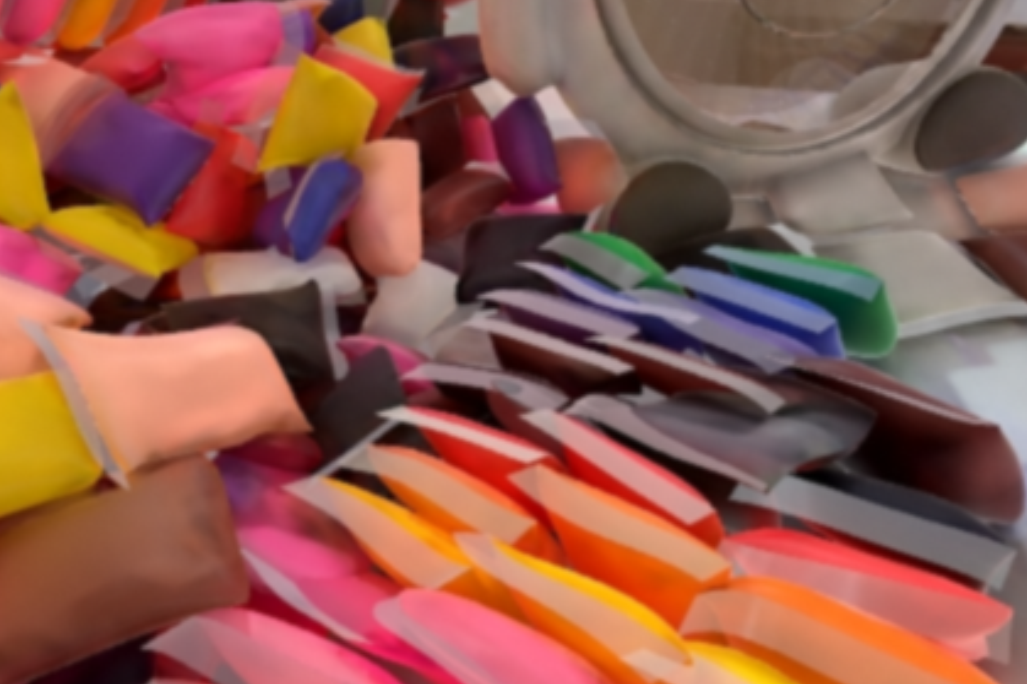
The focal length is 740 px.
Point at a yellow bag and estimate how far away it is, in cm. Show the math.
Position in the image: (295, 101)
Edge pixels: (289, 166), (331, 68)
Size in pixels = sqrt((331 - 289)**2 + (166 - 68)**2) = 107 px
Real size ~ 4.3 cm
Depth = focal length * real size / size in pixels = 740 * 4.3 / 107 = 29.7 cm
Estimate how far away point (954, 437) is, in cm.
18.0
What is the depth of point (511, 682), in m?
0.137
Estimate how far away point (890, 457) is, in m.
0.199
